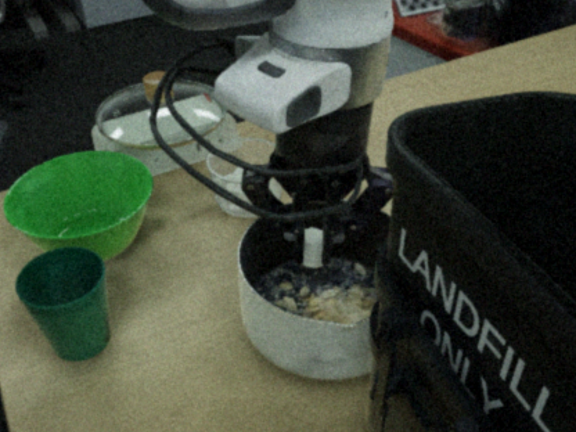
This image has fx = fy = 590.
the dark green cup size along longest axis (centimetres): 10.3
the dark green cup physical width (centimetres): 6.9
viewer distance to the green bowl at 100,208 (centimetres): 70.8
lens-to-dark green cup distance (centimetres): 51.1
